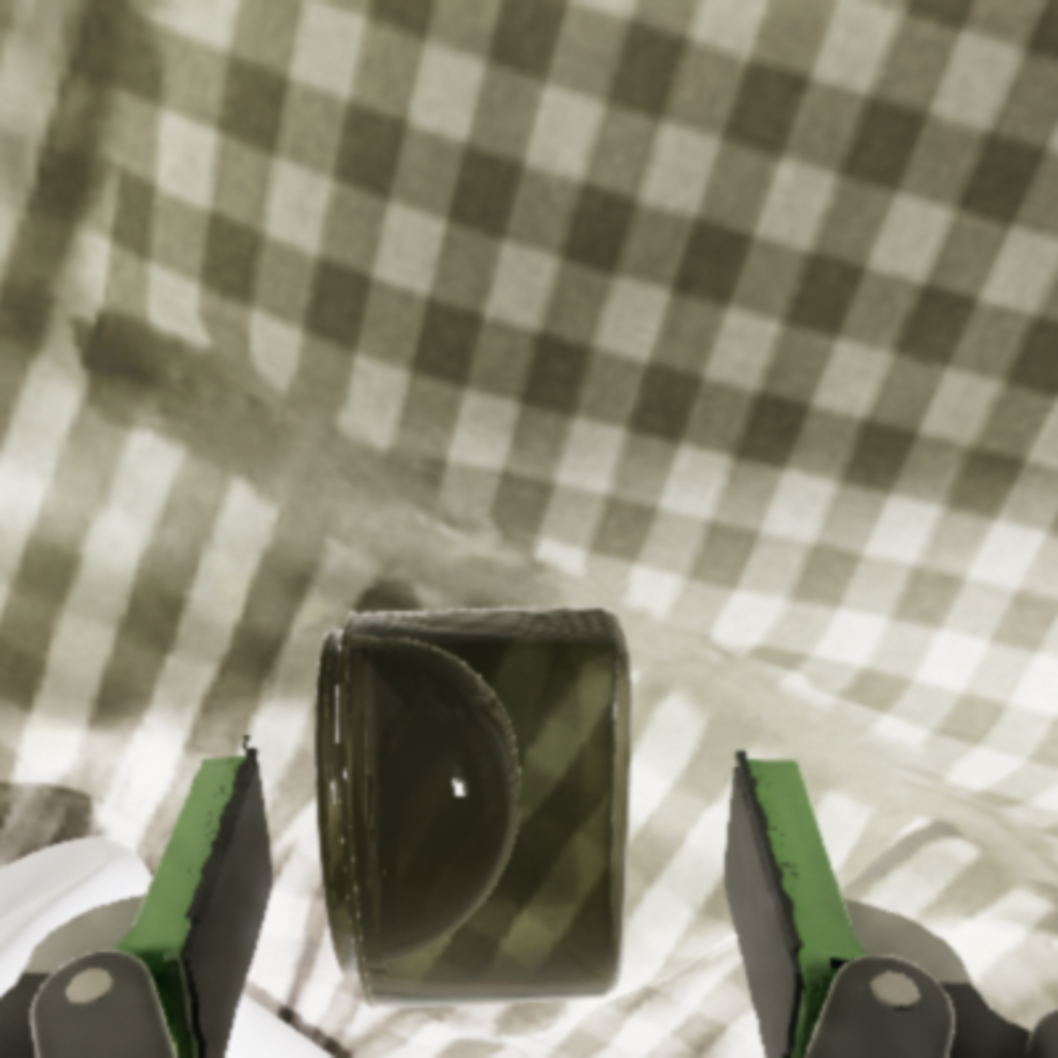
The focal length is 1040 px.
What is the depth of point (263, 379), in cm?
16.9
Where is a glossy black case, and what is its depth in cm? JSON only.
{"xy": [480, 897], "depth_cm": 16.6}
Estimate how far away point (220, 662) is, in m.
0.190
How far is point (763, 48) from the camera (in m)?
0.141
